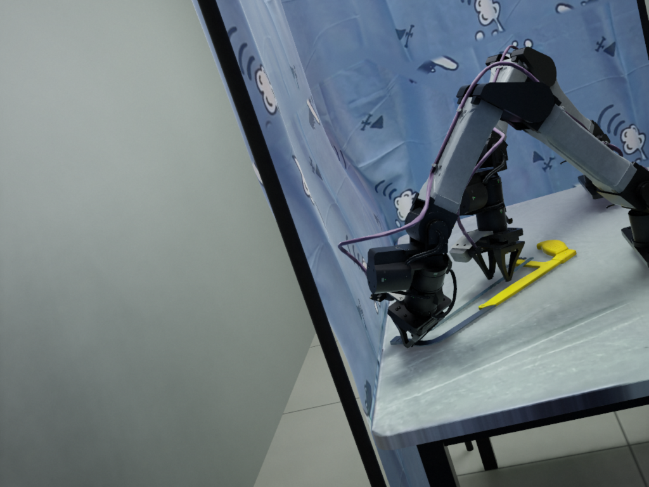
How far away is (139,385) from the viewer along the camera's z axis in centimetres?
188.2

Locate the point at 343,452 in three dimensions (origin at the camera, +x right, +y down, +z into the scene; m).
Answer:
(0.064, 0.719, 2.408)

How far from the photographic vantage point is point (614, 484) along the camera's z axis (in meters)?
1.84

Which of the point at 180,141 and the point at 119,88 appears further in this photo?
the point at 180,141

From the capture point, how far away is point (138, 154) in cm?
221.9

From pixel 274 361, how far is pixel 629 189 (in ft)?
6.38

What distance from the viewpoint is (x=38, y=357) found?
1531 millimetres

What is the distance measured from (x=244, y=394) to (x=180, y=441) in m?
0.52

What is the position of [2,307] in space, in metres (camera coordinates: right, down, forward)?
(-0.673, 0.134, 1.463)

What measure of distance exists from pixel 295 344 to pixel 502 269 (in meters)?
1.93

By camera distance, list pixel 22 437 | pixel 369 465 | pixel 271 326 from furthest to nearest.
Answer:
pixel 271 326
pixel 22 437
pixel 369 465

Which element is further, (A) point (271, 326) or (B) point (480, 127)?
(A) point (271, 326)

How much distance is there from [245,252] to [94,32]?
1082 millimetres

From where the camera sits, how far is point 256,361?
2701 millimetres

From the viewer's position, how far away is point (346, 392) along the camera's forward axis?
978mm

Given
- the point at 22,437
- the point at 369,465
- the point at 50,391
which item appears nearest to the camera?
the point at 369,465

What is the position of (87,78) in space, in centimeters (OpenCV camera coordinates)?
(-69.1, -47.9, 203.7)

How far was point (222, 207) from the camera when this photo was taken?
2779 mm

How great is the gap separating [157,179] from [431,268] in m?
1.40

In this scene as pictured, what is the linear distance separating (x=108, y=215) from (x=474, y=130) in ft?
3.93

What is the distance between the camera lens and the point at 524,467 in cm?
202.4

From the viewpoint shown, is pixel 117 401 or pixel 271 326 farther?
pixel 271 326

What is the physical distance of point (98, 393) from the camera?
1.70 meters
